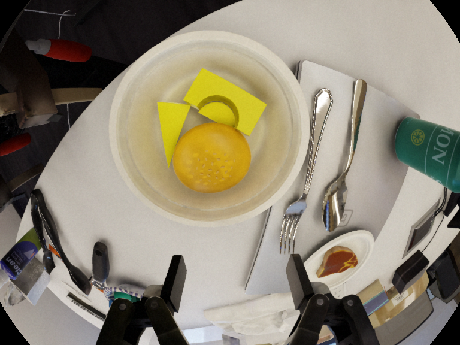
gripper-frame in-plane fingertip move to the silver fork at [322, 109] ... Right: 8.6 cm; up: 10.5 cm.
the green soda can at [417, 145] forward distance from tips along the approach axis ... 3.2 cm.
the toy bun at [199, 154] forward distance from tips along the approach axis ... 3.9 cm.
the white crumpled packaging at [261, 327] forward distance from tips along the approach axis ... 4.8 cm.
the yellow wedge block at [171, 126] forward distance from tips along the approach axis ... 5.0 cm.
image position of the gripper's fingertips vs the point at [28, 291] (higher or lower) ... Higher.
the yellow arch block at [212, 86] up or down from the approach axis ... Up.
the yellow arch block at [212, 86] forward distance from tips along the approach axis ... 5.1 cm.
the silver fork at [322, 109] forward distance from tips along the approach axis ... 7.0 cm.
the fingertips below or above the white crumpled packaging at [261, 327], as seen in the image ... Above.
